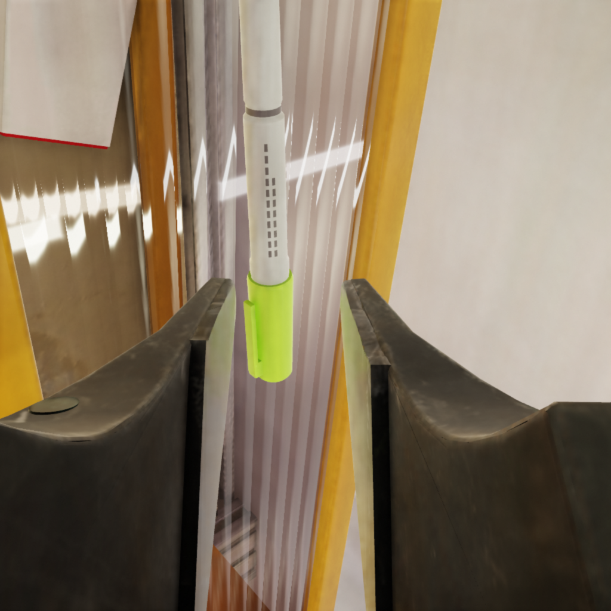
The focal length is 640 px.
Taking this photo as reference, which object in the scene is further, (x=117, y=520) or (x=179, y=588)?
(x=179, y=588)

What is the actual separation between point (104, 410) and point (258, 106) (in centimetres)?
9.4

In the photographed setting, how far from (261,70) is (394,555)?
104 millimetres

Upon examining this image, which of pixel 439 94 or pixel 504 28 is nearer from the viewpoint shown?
pixel 504 28

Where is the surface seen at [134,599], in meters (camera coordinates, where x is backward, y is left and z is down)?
(-0.077, 0.020, 0.035)

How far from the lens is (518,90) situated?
0.243m

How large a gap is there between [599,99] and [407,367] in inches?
6.85

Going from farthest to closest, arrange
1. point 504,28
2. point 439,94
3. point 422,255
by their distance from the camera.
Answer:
point 422,255, point 439,94, point 504,28

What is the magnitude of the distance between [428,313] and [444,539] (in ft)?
0.862

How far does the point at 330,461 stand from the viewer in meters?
0.274

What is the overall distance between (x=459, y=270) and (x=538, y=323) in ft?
0.141

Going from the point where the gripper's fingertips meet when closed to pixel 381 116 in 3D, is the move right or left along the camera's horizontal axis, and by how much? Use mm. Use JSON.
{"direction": "right", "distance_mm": 26}

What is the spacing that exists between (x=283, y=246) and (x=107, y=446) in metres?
0.115

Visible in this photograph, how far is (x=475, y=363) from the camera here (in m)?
0.309

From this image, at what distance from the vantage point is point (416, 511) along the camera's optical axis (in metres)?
0.078

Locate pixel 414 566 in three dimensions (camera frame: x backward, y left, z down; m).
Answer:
(-0.081, -0.014, 0.033)

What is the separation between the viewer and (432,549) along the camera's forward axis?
69 mm

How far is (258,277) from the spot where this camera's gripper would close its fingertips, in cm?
3.5

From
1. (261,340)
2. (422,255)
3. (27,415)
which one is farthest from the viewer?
(422,255)

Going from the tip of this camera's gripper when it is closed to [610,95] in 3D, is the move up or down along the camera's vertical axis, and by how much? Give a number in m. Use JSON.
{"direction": "up", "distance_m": 0.063}

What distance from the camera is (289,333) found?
19.1cm

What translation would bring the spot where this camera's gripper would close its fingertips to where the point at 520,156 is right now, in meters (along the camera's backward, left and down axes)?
(-0.108, -0.088, -0.051)

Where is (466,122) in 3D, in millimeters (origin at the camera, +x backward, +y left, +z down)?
(-265, -66, -75)

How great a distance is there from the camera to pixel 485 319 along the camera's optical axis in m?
0.294

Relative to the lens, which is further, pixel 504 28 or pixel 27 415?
pixel 504 28

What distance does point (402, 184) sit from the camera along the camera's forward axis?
8.12 inches

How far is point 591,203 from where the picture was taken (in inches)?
9.34
